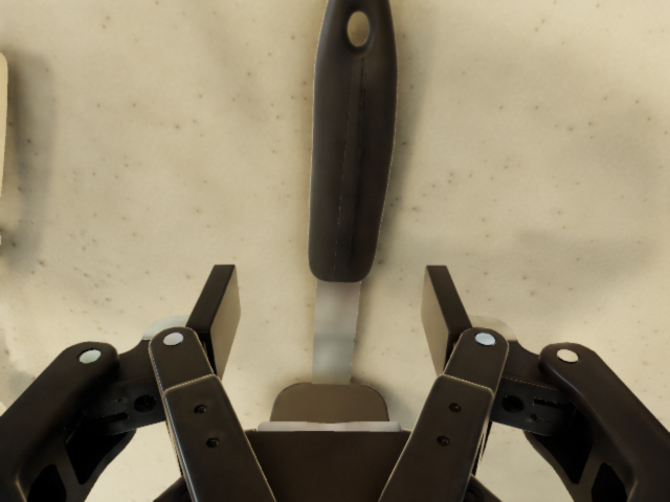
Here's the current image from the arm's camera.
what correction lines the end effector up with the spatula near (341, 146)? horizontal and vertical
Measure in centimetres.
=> 0.4 cm to the right, then 3.9 cm up
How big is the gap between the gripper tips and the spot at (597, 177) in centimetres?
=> about 12.7 cm
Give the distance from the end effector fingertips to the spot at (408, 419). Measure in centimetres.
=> about 14.2 cm
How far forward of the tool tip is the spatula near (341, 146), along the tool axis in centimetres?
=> about 3.5 cm
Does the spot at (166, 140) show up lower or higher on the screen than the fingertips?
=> higher
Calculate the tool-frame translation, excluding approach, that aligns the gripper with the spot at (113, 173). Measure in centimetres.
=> 9.3 cm to the left, then 2.3 cm up
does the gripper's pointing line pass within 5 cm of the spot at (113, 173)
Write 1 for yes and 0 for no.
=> 0
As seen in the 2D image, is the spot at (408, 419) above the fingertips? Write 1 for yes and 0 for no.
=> 0
